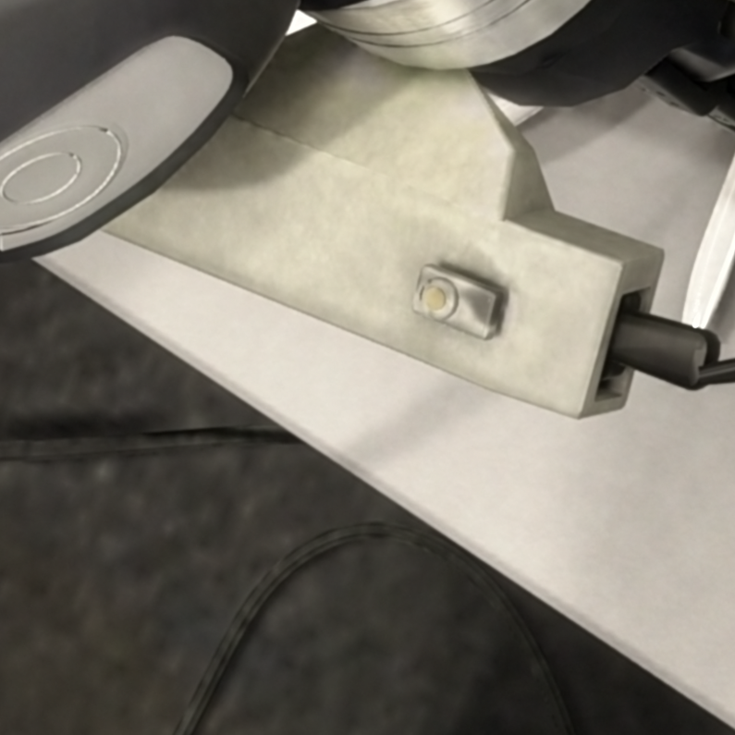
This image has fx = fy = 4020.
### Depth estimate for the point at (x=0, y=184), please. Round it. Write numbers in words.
Thirty-one inches

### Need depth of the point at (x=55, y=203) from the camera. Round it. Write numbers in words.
Thirty-one inches

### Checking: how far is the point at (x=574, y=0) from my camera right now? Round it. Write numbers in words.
Thirty-three inches

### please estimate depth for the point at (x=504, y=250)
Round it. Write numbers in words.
Thirty-three inches

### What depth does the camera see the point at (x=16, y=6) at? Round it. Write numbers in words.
Thirty inches

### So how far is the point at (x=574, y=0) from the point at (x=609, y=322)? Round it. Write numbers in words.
Three inches

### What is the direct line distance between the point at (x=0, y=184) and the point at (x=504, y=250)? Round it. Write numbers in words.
Five inches

